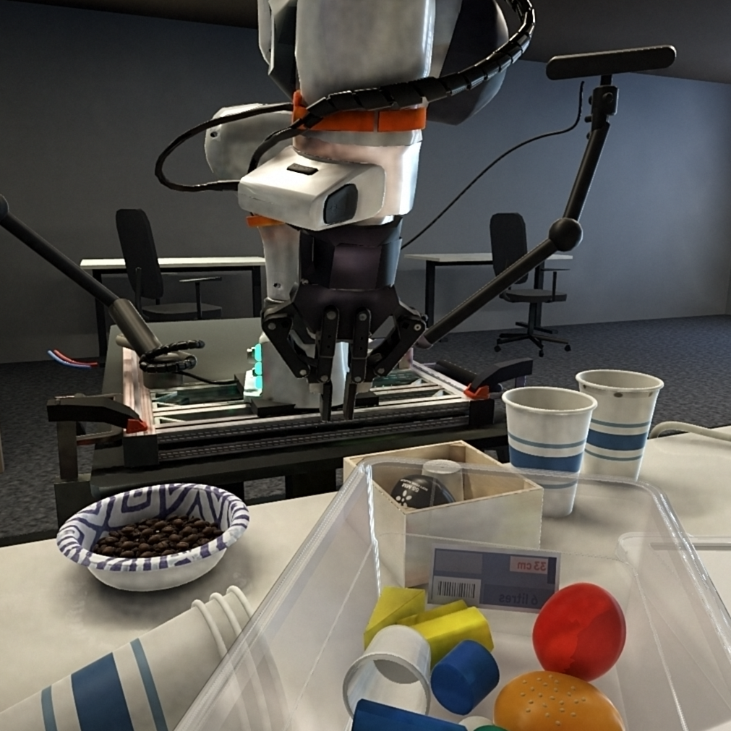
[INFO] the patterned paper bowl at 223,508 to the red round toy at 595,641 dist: 34 centimetres.
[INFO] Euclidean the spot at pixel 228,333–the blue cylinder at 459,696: 139 centimetres.
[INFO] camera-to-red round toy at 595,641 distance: 37 centimetres.
